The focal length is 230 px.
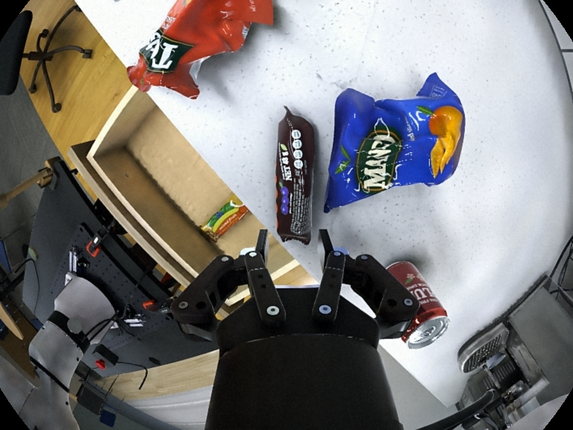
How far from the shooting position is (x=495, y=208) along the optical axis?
0.244 metres

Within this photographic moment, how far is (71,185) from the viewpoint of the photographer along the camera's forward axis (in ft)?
1.070

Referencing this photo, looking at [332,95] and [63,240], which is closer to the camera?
[332,95]

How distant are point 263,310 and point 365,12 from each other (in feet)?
0.877

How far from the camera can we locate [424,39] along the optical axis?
6.43 inches

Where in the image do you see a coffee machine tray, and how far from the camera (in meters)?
(473, 345), 0.354 meters

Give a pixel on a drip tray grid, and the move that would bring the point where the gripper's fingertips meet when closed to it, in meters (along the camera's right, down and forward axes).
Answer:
(465,370), offset (0.482, 0.402, 0.185)

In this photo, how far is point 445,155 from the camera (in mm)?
147

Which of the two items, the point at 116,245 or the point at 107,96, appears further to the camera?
the point at 107,96

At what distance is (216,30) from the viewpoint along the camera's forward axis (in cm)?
13.5

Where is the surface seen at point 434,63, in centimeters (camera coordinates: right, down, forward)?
(15.9, -16.3, 17.4)

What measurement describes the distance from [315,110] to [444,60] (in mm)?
165

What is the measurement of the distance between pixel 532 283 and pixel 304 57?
0.712 meters

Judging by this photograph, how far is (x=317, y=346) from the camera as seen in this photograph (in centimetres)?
6.5

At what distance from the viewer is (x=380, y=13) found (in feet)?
0.510

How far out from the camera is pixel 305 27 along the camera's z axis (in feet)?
0.548

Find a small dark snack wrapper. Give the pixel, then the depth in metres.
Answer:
(298, 137), 0.185 metres

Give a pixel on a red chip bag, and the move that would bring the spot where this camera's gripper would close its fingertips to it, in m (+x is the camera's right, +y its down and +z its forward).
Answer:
(166, 64), offset (-0.089, -0.124, -0.083)

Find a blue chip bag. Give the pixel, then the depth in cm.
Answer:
(371, 131), 16.9 cm

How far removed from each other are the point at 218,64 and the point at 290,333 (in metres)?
0.225

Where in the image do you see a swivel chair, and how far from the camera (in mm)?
[86,56], 722 mm

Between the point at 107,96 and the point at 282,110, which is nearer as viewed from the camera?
the point at 282,110

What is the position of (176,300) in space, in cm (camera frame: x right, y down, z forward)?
(-6.0, 4.7, 11.1)
